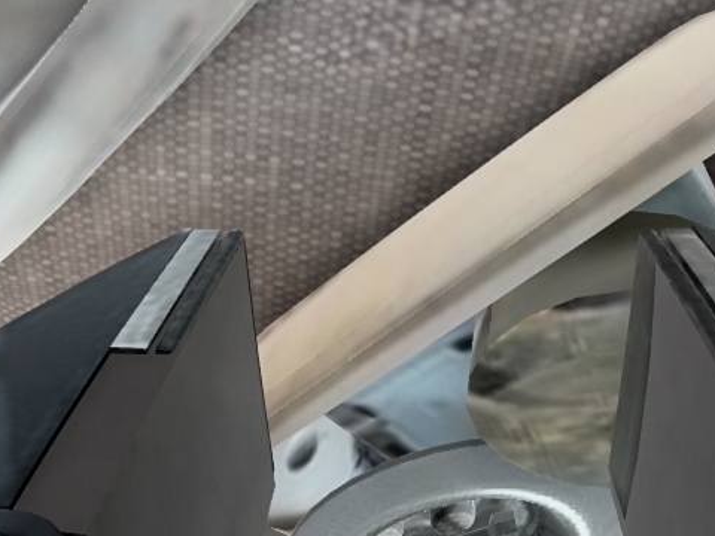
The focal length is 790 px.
Between the spot at pixel column 373, row 349 and the spot at pixel column 236, row 398, the nearer to the camera turns out to be the spot at pixel column 236, row 398.
From the viewpoint of this photo, the spot at pixel column 653, row 198 is 97 millimetres away.
Between the spot at pixel column 79, row 3 and the spot at pixel column 675, row 249, the nearer to the camera turns out to be the spot at pixel column 675, row 249.
The camera's distance to the spot at pixel column 11, row 167 comes out to 100 millimetres.
From the viewpoint of this photo, the spot at pixel column 526, row 331 is 92 millimetres away.
